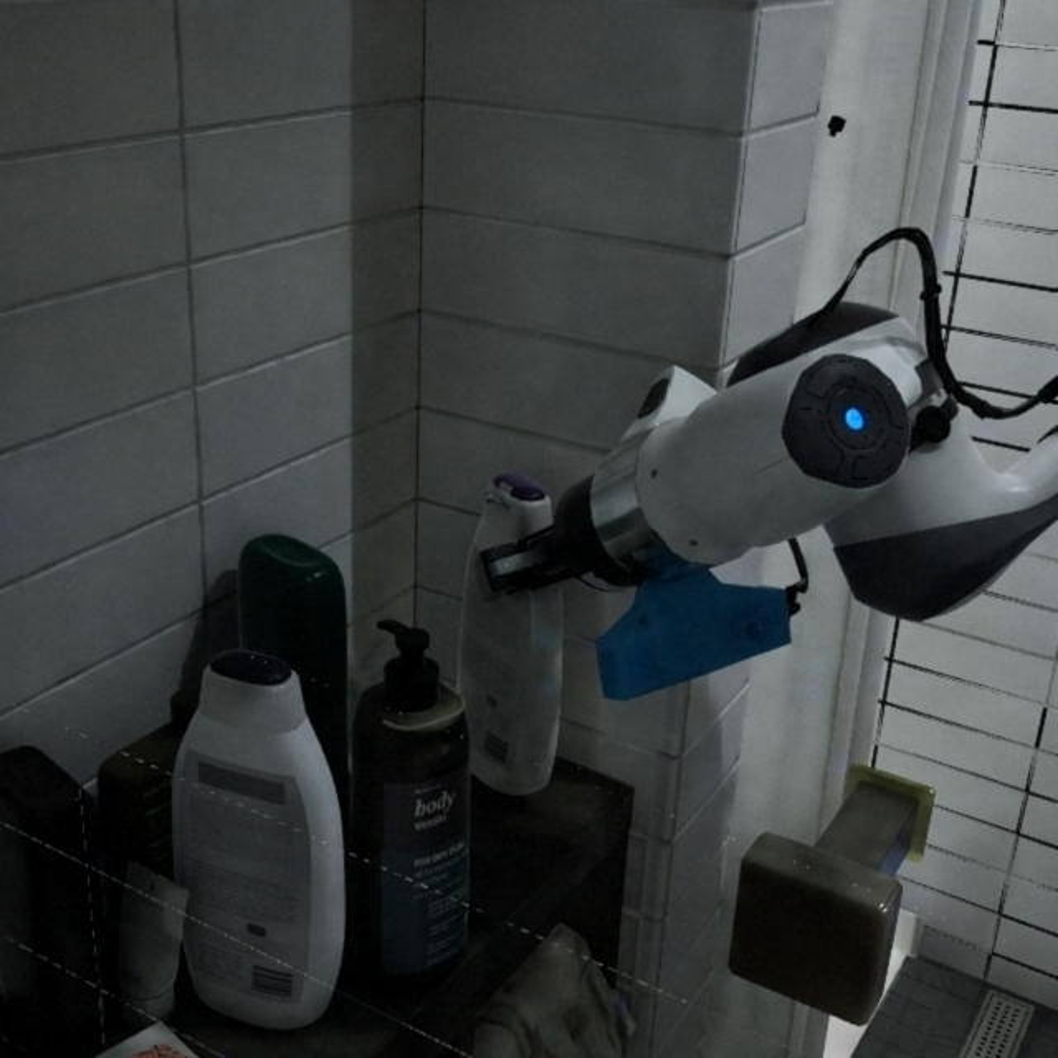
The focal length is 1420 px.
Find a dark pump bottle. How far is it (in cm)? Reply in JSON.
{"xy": [394, 791], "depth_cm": 79.7}
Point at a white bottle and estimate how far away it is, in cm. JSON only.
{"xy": [286, 782], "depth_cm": 75.6}
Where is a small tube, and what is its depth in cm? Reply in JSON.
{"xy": [142, 966], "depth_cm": 80.0}
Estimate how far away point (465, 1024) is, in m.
0.909
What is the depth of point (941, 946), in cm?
226.3
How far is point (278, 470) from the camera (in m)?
0.938
